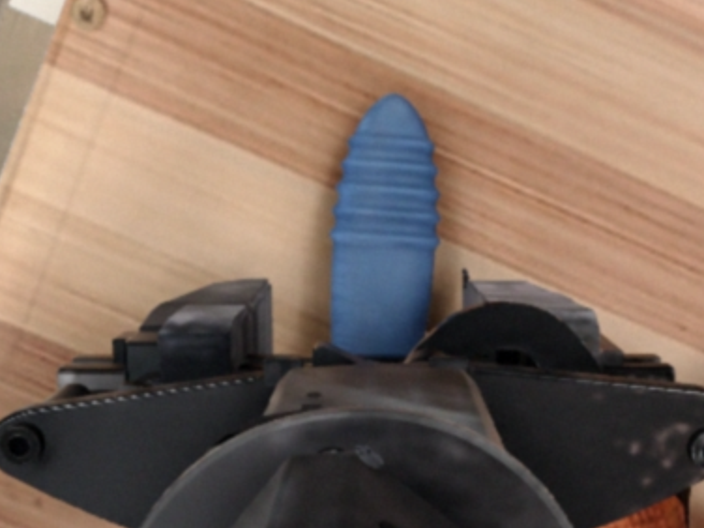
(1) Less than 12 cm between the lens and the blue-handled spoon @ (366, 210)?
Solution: no
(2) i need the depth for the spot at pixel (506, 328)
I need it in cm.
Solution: Approximately 11.2 cm.
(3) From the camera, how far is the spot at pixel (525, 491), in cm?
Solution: The camera is 6.1 cm from the spot at pixel (525, 491).
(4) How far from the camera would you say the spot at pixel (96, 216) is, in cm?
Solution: 18.3 cm or so.
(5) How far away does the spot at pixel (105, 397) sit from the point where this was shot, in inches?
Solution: Its depth is about 4.2 in.
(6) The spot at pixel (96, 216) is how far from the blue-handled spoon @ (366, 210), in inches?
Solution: I get 2.5 in.
